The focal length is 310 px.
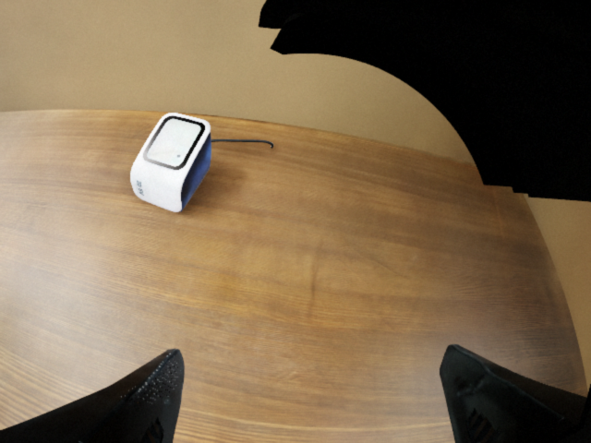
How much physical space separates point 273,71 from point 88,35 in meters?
0.380

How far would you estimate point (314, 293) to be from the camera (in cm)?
37.6

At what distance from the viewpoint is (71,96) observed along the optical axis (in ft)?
1.725

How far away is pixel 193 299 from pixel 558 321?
1.971 feet

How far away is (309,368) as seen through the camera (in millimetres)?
316

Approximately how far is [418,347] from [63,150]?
0.682 m

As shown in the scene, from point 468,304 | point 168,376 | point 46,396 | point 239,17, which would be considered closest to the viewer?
point 168,376

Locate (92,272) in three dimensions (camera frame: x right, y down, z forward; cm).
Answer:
(-26.6, 6.7, 33.9)

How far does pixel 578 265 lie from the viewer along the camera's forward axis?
0.403 metres

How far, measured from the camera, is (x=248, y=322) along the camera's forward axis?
34.0cm

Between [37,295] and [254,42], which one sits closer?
[37,295]

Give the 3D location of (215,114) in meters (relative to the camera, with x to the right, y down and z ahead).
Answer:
(-0.161, -0.215, 0.581)

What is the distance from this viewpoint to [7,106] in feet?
1.706

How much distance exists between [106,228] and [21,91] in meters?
0.532

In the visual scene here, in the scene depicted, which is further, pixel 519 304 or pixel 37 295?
pixel 519 304

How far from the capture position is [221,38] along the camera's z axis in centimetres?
45.2

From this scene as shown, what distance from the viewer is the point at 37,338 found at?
268 millimetres
